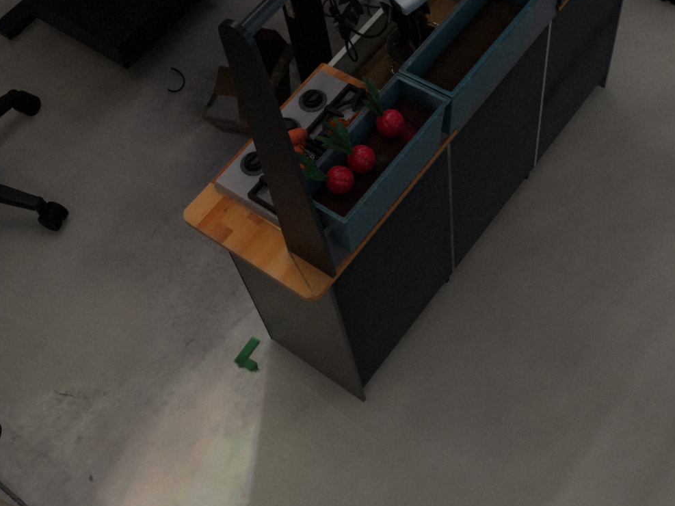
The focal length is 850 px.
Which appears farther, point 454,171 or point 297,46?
point 297,46

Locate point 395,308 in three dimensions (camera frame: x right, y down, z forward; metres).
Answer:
(0.116, 0.109, 1.691)

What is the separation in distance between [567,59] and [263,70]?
105.1 cm

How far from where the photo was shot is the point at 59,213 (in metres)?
2.13

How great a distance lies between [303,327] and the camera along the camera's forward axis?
1661 millimetres

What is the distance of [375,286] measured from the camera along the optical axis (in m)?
1.54

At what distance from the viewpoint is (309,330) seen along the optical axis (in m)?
1.65

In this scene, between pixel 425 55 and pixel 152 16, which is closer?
pixel 425 55

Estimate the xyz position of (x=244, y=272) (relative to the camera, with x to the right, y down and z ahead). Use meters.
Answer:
(-0.179, 0.038, 1.633)

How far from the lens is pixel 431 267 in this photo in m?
1.75

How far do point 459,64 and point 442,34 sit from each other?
0.178 feet

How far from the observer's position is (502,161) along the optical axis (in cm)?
178.2

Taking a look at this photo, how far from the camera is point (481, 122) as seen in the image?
1564mm

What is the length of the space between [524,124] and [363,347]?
1.898 ft

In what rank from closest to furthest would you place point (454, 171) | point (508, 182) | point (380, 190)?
point (380, 190)
point (454, 171)
point (508, 182)

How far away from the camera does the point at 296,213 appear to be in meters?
1.21

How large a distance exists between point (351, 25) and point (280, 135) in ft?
1.68
